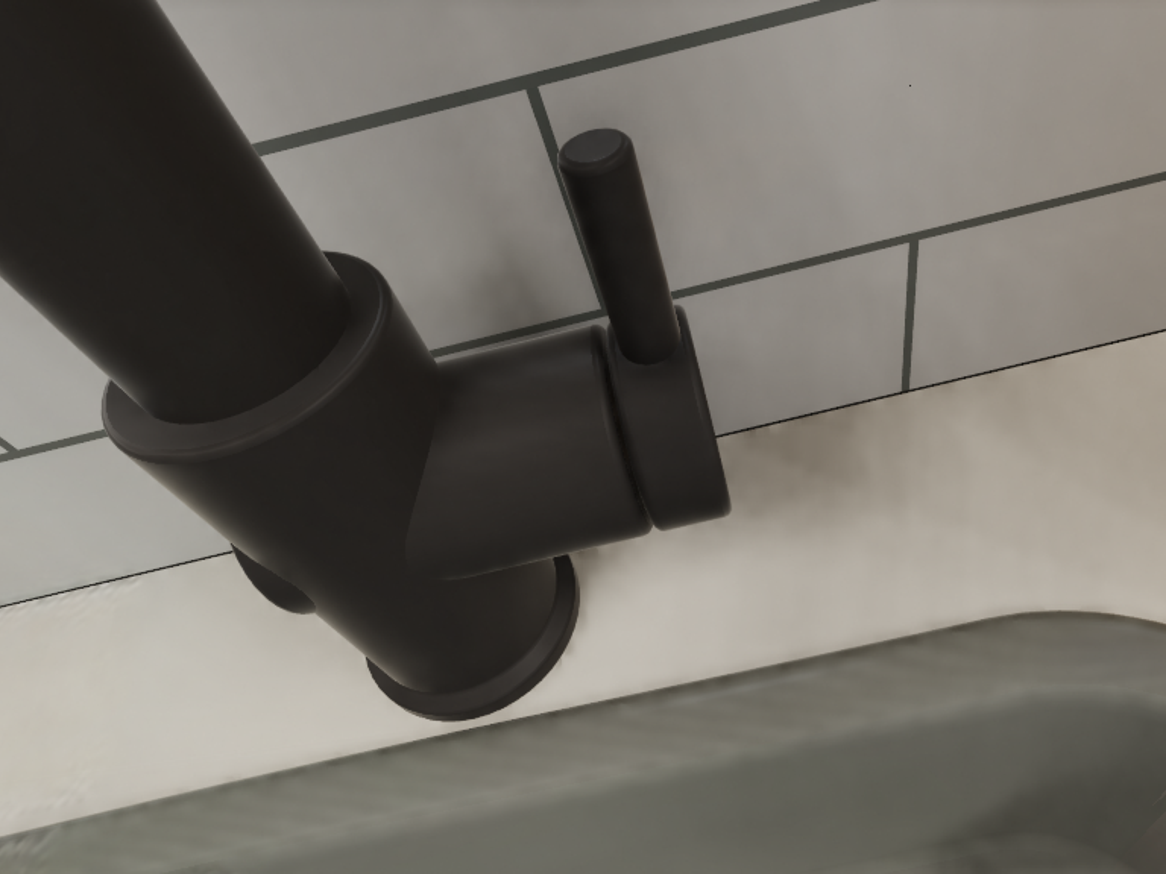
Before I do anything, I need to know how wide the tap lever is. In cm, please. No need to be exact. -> Around 1 centimeter across.
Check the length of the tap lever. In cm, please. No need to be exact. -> 5 centimeters, roughly.
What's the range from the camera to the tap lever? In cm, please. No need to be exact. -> I'd estimate 7 centimeters.
